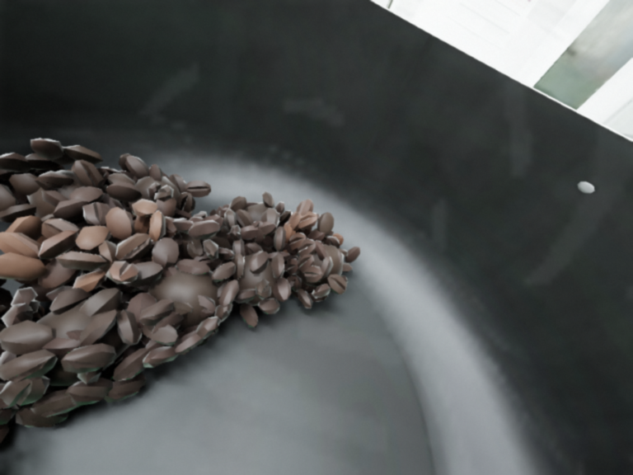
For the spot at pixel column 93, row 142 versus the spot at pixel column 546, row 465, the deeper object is the spot at pixel column 93, row 142.
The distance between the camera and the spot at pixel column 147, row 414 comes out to 2.9 in.
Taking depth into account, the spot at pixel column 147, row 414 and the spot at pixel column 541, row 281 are 5.7 in apart.
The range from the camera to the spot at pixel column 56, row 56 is 3.4 in.
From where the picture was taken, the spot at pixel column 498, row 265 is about 4.4 in away.
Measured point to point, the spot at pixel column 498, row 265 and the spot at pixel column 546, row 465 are 2.8 in apart.
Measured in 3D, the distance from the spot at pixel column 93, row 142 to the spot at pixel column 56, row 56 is 1.2 in.
